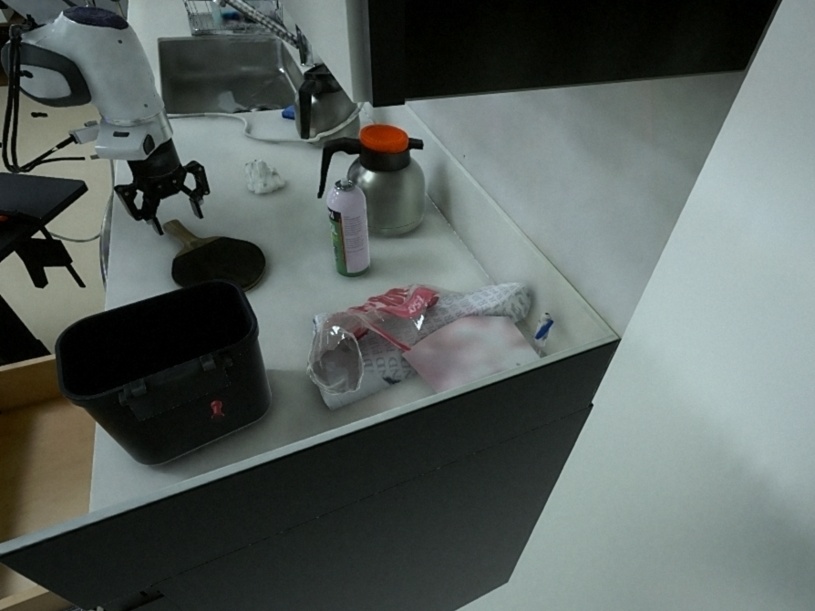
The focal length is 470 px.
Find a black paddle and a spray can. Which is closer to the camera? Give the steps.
Black paddle: pixel (216, 254), depth: about 85.2 cm
Spray can: pixel (339, 204), depth: about 75.4 cm
Depths: 75.4 < 85.2
Closer to the camera: spray can
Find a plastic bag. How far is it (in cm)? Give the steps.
Pixel: (393, 312)
Opposite edges: (310, 376), (431, 284)
Apparent size = sqrt((431 - 310)^2 + (376 - 284)^2) = 152 px
Actual size: about 20.5 cm
Distance from the camera = focal length * actual size / apparent size = 470 * 20.5 / 152 = 63.4 cm
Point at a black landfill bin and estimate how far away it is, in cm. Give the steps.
Pixel: (182, 355)
Opposite edges: (142, 300), (187, 452)
Apparent size = sqrt((187 - 142)^2 + (452 - 300)^2) = 159 px
Actual size: about 19.4 cm
Distance from the camera = focal length * actual size / apparent size = 470 * 19.4 / 159 = 57.3 cm
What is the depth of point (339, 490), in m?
0.53
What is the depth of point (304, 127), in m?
1.13
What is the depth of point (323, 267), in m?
0.87
